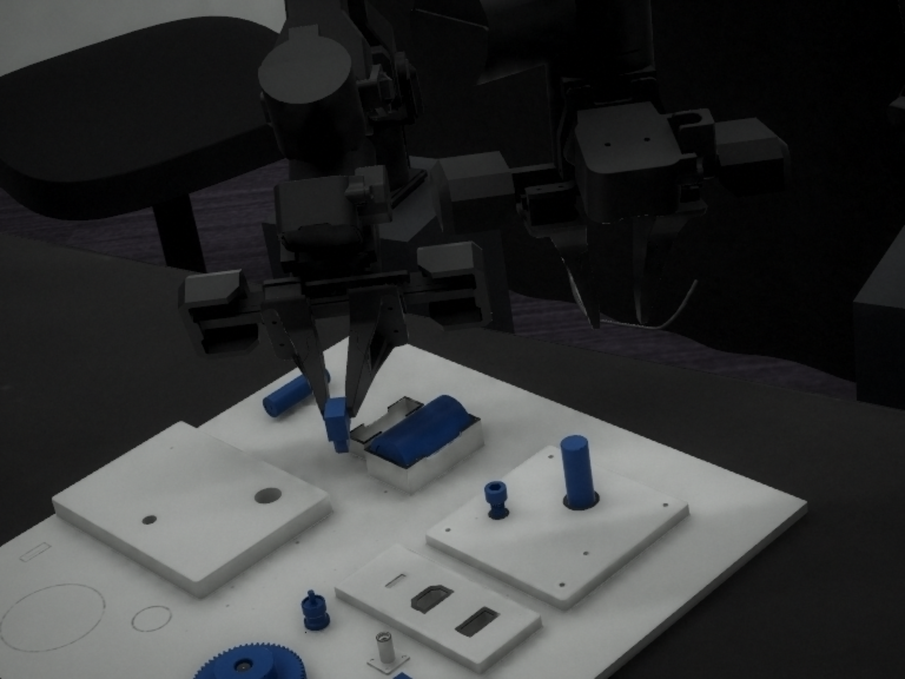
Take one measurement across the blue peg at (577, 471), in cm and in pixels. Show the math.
True size ≈ 4.4 cm
Edge pixels: (572, 435), (582, 507)
Size in pixels = √((582 - 572)² + (507 - 435)²) = 73 px
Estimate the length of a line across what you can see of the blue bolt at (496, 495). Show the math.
True size ≈ 2.2 cm
Edge pixels: (496, 480), (496, 517)
Size in pixels = 517 - 480 = 37 px
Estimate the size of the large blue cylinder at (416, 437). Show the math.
True size ≈ 6.0 cm
Edge pixels: (386, 457), (463, 406)
Size in pixels = √((463 - 386)² + (457 - 406)²) = 92 px
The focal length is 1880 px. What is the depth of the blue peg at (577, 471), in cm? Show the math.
Depth = focal length · true size / size in pixels = 1880 · 4.4 / 73 = 113.3 cm
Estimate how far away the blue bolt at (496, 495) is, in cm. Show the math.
Depth = focal length · true size / size in pixels = 1880 · 2.2 / 37 = 111.8 cm
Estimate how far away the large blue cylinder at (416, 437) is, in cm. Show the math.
Depth = focal length · true size / size in pixels = 1880 · 6.0 / 92 = 122.6 cm
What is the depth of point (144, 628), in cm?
107.7
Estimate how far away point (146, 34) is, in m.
2.75
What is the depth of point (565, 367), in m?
1.27
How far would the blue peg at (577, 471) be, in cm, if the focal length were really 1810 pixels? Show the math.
Depth = focal length · true size / size in pixels = 1810 · 4.4 / 73 = 109.1 cm
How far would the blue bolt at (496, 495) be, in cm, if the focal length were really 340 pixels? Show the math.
Depth = focal length · true size / size in pixels = 340 · 2.2 / 37 = 20.2 cm
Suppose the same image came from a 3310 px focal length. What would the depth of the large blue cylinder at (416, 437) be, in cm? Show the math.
Depth = focal length · true size / size in pixels = 3310 · 6.0 / 92 = 215.9 cm
